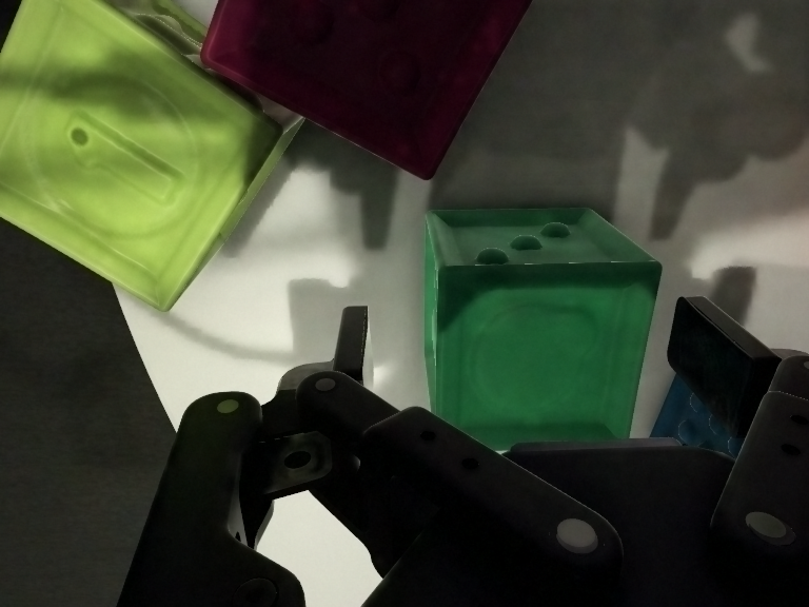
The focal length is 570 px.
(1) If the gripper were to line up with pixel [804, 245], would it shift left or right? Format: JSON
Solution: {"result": "right"}
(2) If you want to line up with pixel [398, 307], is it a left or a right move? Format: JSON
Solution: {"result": "left"}
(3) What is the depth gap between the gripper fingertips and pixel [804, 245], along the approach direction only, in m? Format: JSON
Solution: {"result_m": 0.022}
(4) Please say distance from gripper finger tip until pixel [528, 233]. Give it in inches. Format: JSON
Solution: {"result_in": 0.9}
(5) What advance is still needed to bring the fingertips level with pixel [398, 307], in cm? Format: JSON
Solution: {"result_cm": 2.2}
